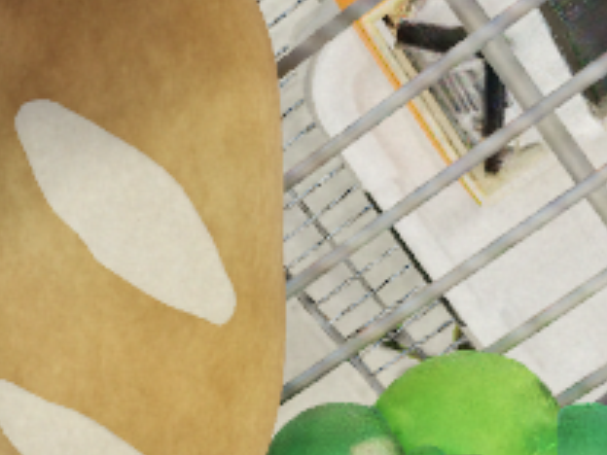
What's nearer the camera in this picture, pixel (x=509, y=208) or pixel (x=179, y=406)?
pixel (x=179, y=406)
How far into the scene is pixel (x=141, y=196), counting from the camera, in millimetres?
177 millimetres
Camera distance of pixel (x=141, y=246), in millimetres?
179 millimetres
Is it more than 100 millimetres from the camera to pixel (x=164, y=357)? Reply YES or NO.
YES
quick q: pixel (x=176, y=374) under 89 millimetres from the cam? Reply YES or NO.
NO
